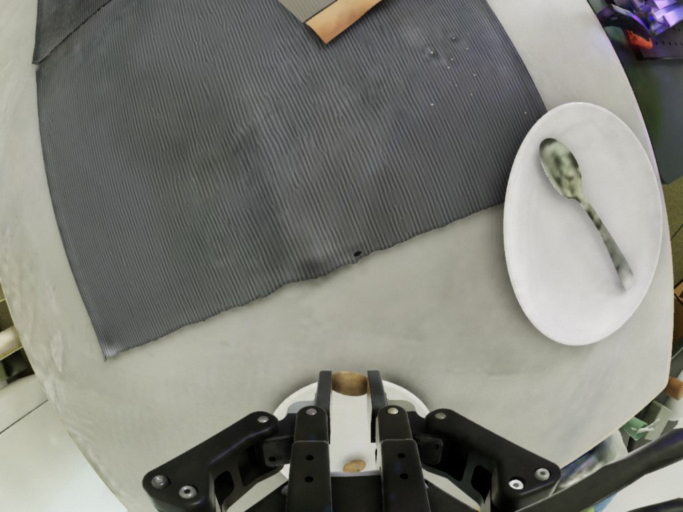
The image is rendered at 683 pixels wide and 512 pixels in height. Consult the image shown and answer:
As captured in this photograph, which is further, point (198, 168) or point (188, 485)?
point (198, 168)

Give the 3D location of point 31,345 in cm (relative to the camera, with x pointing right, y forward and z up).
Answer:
(-36.7, 23.2, -10.6)

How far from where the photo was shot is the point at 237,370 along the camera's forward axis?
0.748 feet

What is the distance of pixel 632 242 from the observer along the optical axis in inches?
7.96

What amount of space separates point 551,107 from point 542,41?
0.07 m

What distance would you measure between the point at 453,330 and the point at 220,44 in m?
0.28

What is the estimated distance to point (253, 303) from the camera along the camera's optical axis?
0.22 metres

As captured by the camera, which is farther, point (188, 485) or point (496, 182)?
point (496, 182)

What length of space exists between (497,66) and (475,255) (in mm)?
151

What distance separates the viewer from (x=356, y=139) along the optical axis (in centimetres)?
20.4

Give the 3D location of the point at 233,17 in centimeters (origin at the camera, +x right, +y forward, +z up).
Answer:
(-8.6, 19.1, 19.0)

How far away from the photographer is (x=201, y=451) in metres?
0.08

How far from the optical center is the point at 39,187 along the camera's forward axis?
0.21 meters

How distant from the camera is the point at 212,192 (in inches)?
8.22

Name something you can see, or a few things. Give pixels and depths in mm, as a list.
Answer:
- spoon [561, 175]: 191 mm

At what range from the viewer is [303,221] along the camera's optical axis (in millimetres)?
211

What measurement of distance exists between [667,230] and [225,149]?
1.444 feet
